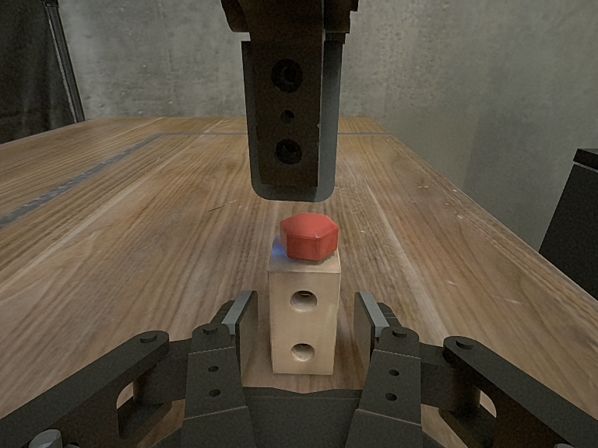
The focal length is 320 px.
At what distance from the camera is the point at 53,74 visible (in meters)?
0.767

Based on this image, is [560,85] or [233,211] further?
[560,85]

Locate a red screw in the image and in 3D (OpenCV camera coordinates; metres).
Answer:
[302, 240], at (0.001, 0.007, 0.126)

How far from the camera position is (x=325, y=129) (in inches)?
3.00

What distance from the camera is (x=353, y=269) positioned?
23.6 centimetres

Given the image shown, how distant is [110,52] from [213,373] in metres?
1.007

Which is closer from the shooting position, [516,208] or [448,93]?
[448,93]

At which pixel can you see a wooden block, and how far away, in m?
(311, 318), 0.139 m

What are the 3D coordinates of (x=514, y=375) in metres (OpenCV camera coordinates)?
(0.057, 0.040, 0.084)

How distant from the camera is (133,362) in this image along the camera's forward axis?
0.089m

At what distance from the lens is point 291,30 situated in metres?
0.060

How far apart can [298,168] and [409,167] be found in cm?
42.3

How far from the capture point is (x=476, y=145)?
0.892m

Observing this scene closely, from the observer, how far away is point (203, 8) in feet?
2.544

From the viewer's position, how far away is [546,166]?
2.982ft

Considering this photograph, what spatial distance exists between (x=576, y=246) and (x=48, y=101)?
3.580ft

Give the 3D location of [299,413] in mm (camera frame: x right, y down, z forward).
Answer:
(0, 42, 72)

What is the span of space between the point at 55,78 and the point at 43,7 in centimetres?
15.2

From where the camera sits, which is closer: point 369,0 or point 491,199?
point 369,0
